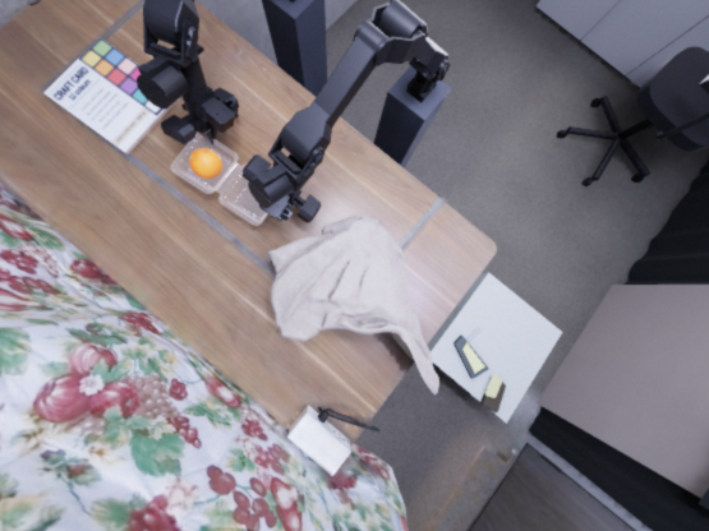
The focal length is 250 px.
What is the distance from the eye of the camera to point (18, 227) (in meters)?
0.54

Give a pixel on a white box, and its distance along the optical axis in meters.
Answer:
(302, 430), 0.602 meters

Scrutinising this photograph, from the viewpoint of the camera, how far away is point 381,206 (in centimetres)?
70.6

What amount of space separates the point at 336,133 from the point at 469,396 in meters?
1.62

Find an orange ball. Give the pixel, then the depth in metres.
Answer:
(198, 160), 0.596 metres

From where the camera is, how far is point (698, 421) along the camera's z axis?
101.6 cm

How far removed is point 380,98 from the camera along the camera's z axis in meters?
1.66

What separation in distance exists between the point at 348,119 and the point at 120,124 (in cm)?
129.2

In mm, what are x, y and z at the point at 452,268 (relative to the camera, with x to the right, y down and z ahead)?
(274, 5, 709)

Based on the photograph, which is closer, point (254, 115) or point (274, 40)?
point (254, 115)

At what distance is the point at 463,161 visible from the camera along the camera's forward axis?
1.68 m

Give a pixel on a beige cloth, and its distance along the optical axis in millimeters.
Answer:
(309, 296), 519 millimeters

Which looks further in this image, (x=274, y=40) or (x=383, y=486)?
(x=274, y=40)

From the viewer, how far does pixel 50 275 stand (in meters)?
0.53

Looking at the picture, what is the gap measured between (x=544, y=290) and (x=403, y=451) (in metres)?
1.32

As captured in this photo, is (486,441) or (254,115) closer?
(254,115)

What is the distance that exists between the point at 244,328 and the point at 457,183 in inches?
61.81

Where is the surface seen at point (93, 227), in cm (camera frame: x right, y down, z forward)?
(-68.4, -10.2, 64.0)

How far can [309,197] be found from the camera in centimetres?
60.2

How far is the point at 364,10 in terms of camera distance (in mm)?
1706
